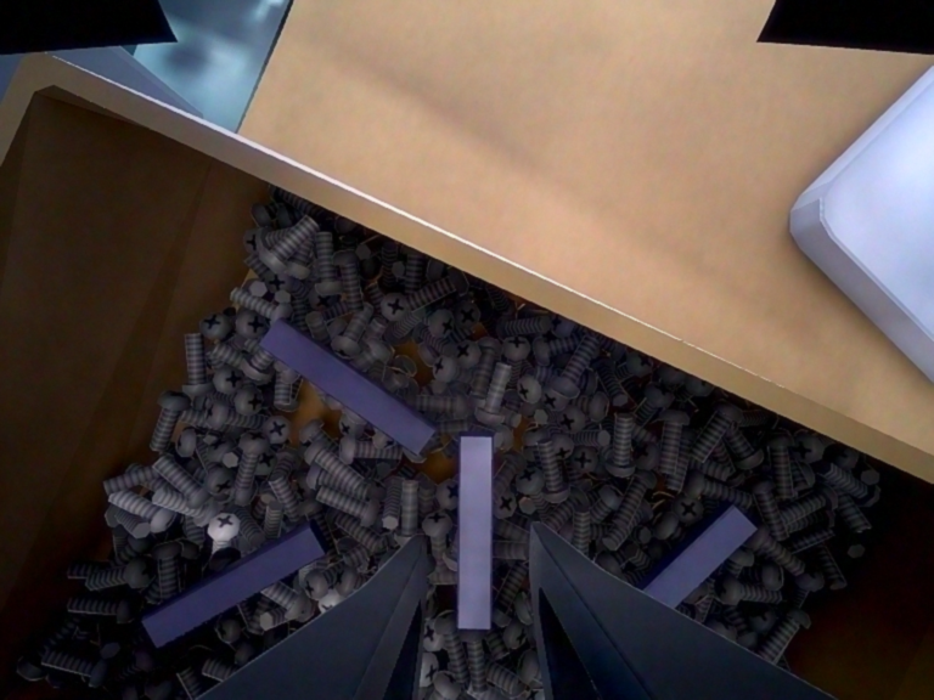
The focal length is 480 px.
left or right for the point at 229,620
Left, no doubt.

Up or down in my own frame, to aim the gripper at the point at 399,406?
You'd move up.

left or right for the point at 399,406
Left, no doubt.

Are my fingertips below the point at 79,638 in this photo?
No.

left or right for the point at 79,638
Left, no doubt.

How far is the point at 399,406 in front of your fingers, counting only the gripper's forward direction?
Around 2.0 cm to go.

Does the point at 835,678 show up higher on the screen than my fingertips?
No.

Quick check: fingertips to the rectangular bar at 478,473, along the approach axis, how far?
Something like 1.5 cm.

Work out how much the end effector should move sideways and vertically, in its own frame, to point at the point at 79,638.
It's 11.1 cm left and 3.6 cm down.

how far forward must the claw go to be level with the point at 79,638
That'd be 1.0 cm.

